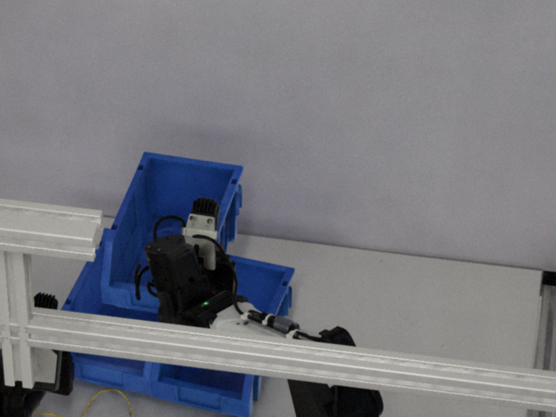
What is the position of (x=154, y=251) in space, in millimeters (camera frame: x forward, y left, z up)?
(2969, 164, -57)

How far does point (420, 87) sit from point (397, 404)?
18.70 inches

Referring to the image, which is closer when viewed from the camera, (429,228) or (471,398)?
(471,398)

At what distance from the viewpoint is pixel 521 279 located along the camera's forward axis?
11.564 ft

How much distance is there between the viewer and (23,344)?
2268 mm

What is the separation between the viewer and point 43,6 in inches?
132.30

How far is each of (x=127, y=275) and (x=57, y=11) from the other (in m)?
0.426

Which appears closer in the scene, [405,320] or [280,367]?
[280,367]

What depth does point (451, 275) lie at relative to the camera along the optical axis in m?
3.529

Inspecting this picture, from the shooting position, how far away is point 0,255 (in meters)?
2.191

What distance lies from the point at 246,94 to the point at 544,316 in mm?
584

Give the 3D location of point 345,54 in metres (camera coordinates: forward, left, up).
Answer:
(3.328, -0.100, 0.230)

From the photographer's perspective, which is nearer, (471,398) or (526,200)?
(471,398)

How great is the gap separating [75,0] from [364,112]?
46.6cm

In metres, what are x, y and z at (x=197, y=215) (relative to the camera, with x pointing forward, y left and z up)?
(3.059, 0.110, -0.010)

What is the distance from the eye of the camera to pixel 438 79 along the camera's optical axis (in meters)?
3.333

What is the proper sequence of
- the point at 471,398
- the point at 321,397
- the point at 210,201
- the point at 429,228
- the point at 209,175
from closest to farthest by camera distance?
the point at 471,398 < the point at 321,397 < the point at 210,201 < the point at 209,175 < the point at 429,228

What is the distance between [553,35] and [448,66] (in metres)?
0.166

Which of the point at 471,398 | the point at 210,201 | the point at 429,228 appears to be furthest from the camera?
the point at 429,228

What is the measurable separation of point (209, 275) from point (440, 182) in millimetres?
543

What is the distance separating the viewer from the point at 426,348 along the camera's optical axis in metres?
3.405

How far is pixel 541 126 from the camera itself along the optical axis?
132.32 inches

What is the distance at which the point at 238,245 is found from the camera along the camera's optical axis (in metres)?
3.571
